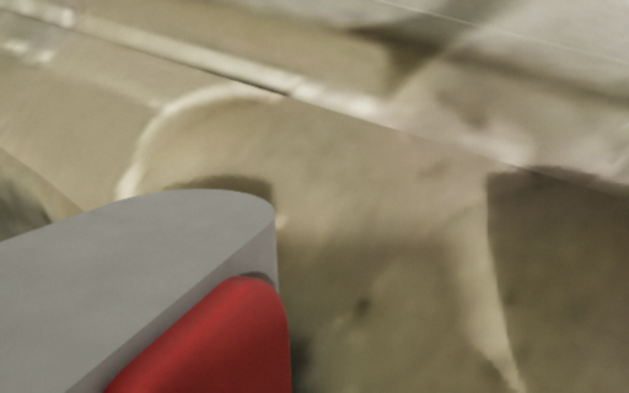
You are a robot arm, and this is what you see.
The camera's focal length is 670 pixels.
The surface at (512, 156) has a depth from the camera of 13 cm.
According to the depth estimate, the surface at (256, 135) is 13 cm from the camera.
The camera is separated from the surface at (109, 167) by 13 cm.
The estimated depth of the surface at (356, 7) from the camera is 13 cm.
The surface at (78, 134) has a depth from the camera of 13 cm.
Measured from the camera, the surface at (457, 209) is 13 cm away.
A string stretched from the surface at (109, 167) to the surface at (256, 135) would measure 3 cm.
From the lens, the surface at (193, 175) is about 13 cm away.
